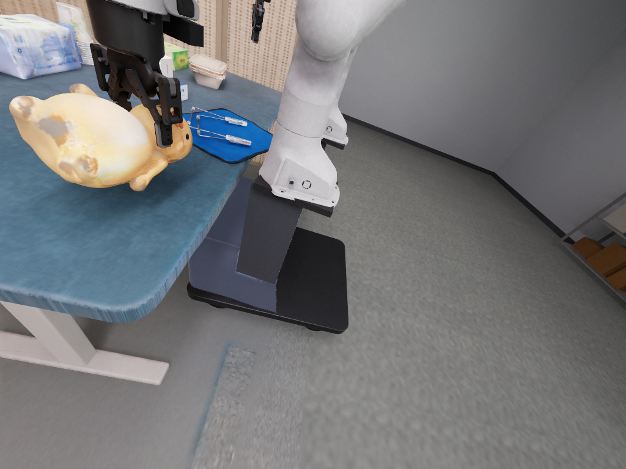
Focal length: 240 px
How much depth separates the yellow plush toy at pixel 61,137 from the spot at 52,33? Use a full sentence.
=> The difference in camera distance, the spot at 52,33 minus the yellow plush toy at pixel 61,137, is 13.9 inches.
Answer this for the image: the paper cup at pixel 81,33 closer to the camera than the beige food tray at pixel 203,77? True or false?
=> True.
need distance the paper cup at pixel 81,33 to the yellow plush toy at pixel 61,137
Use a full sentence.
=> The paper cup at pixel 81,33 and the yellow plush toy at pixel 61,137 sit about 31.5 inches from each other.
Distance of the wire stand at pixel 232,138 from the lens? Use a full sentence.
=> The wire stand at pixel 232,138 appears at a camera distance of 26.9 inches.
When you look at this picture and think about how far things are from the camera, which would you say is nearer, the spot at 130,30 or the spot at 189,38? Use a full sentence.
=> Out of the spot at 130,30 and the spot at 189,38, closest to the camera is the spot at 130,30.
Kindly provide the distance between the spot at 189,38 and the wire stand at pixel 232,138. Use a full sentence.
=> The spot at 189,38 and the wire stand at pixel 232,138 are 14.2 inches apart.
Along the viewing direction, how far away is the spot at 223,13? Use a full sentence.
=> The distance between the lens and the spot at 223,13 is 55.7 inches.
